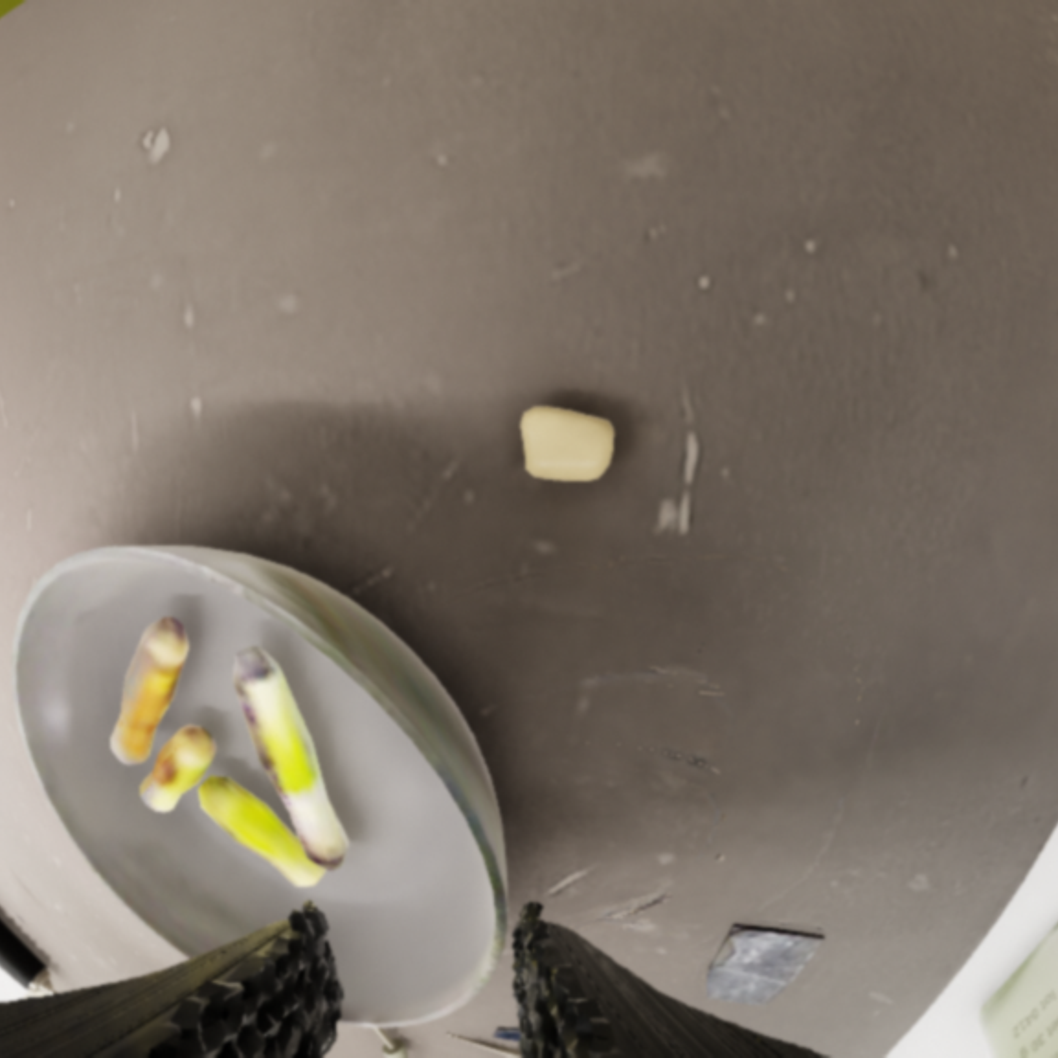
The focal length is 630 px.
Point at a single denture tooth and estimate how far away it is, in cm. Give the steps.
Location: (575, 456)
Endpoints: (523, 443), (613, 443)
Span in pixels = 613 - 523 = 90 px
Real span: about 1.1 cm
Depth = focal length * real span / span in pixels = 630 * 1.1 / 90 = 7.7 cm
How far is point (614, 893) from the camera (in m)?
0.095
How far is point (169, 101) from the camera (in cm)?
8.1
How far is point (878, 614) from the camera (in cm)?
7.1
